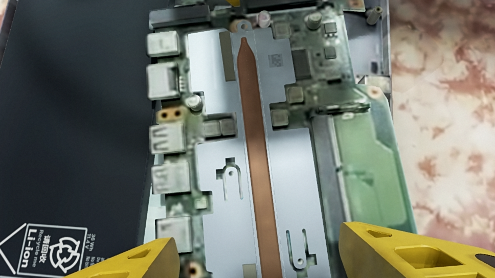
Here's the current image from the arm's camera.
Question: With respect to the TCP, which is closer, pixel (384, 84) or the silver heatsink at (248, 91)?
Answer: silver heatsink

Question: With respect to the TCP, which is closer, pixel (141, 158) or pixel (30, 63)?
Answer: pixel (141, 158)

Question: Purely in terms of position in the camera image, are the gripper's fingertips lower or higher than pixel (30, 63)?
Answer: lower

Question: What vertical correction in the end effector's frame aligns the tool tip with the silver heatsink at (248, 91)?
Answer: up: 4.2 cm

